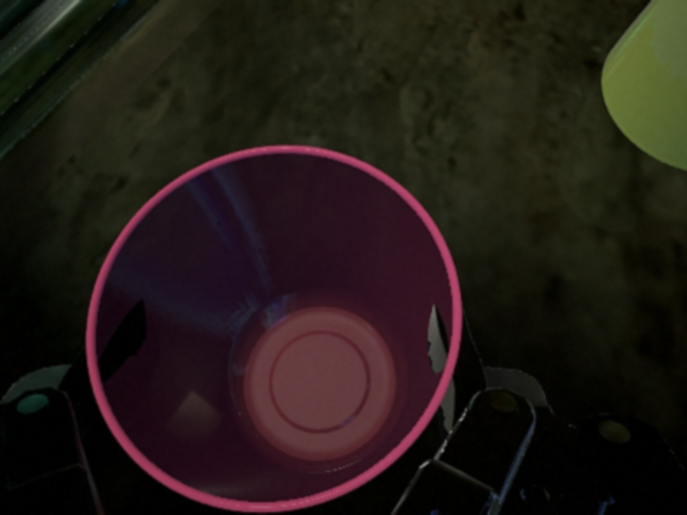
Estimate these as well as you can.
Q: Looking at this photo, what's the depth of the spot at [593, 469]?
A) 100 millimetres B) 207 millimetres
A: A) 100 millimetres
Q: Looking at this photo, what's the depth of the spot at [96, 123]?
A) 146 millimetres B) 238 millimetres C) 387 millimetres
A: B) 238 millimetres
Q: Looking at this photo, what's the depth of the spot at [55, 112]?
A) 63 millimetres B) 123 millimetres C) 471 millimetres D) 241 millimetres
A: D) 241 millimetres
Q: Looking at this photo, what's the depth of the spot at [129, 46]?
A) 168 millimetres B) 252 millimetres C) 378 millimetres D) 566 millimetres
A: B) 252 millimetres
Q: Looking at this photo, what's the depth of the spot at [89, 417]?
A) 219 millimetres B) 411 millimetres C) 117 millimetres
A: C) 117 millimetres
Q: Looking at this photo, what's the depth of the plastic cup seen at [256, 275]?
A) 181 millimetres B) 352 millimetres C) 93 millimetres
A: A) 181 millimetres
